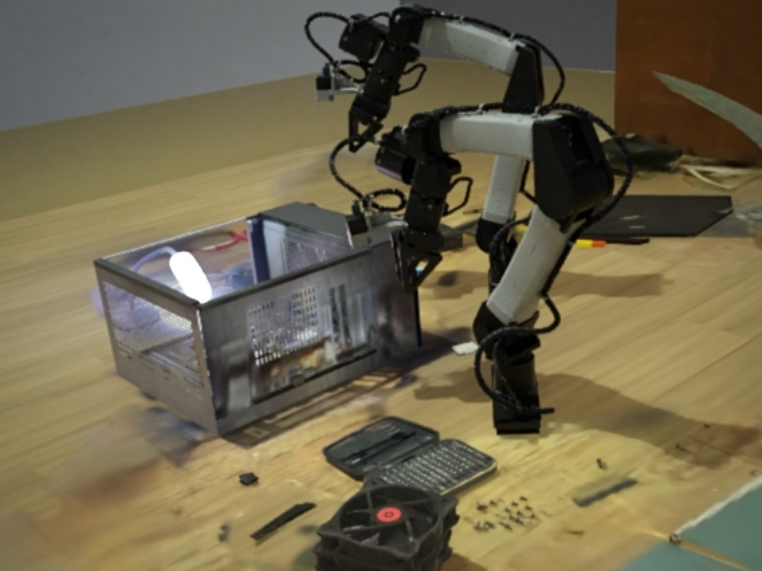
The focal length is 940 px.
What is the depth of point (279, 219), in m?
1.704
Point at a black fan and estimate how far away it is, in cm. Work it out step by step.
Pixel: (392, 511)
Edge pixels: (338, 510), (442, 540)
Span in pixels = √((442 − 338)² + (540 − 510)²) = 108 px
Actual span ≈ 12.4 cm
Depth = focal length × actual span ÷ span in pixels = 940 × 12.4 ÷ 108 = 107.9 cm
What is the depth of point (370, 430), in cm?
138.2
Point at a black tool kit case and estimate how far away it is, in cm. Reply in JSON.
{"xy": [458, 467], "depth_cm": 126.1}
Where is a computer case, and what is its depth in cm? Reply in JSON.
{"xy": [319, 288], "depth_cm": 147.9}
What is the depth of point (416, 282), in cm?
143.8
